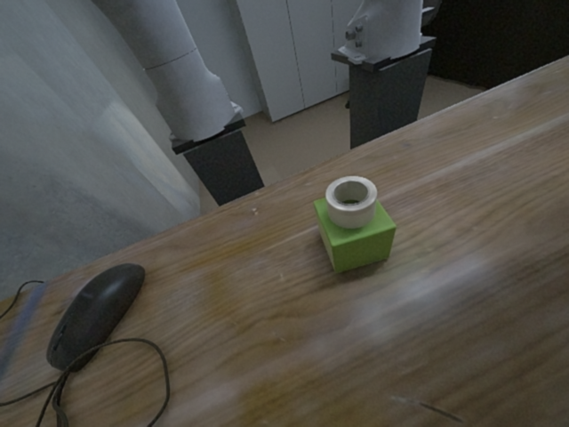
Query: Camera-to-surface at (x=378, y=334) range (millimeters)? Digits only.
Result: 166
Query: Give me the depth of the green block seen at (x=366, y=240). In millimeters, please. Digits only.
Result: 172
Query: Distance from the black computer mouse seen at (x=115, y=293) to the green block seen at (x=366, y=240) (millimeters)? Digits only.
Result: 261
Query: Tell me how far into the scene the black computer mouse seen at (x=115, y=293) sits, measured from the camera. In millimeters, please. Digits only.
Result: 225
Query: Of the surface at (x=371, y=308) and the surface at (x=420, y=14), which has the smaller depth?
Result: surface at (x=371, y=308)
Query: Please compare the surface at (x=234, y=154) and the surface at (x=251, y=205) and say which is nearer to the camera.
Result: surface at (x=251, y=205)
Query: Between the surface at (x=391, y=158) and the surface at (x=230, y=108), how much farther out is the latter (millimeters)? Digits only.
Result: 192
